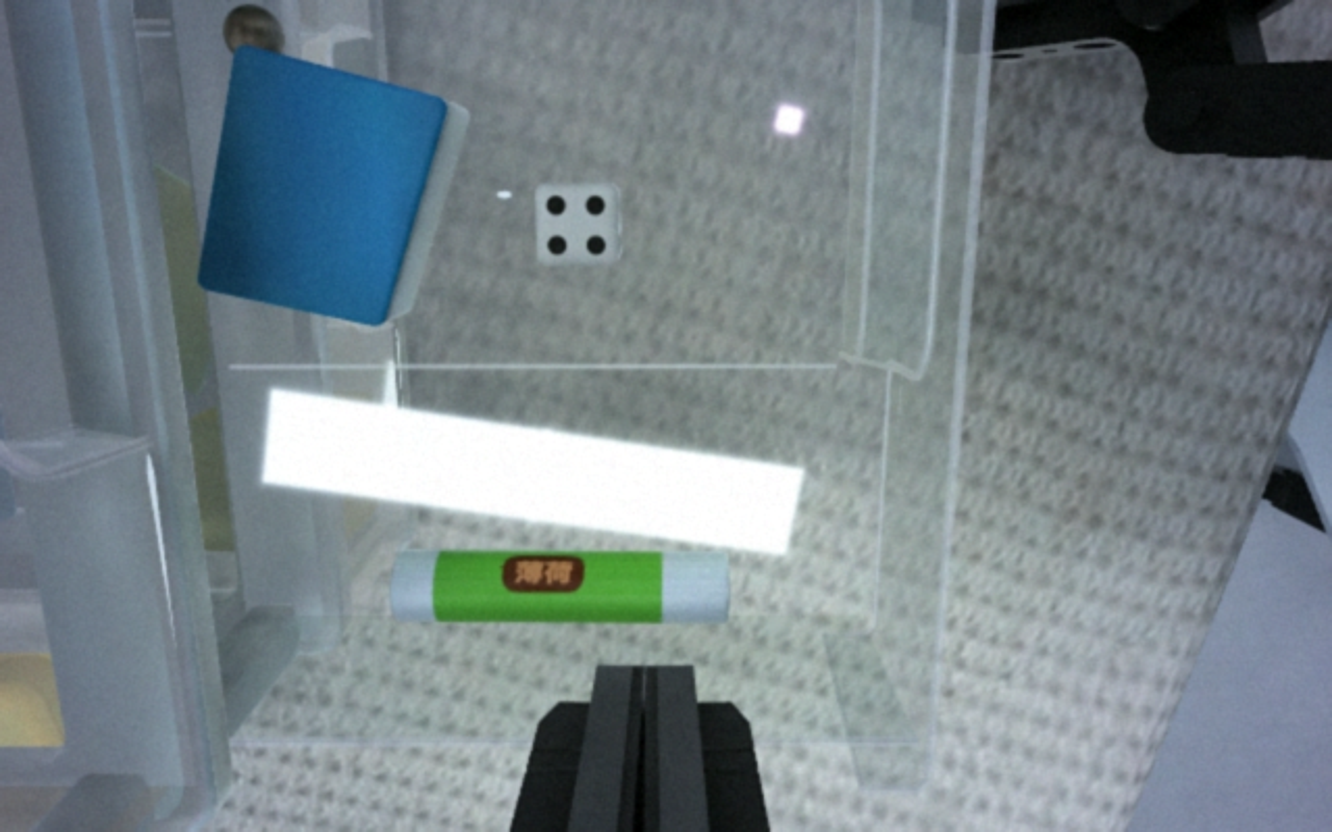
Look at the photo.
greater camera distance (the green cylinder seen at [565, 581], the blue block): The green cylinder.
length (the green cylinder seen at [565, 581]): 50 millimeters.
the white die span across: 16 millimeters.
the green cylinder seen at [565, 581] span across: 15 millimeters.
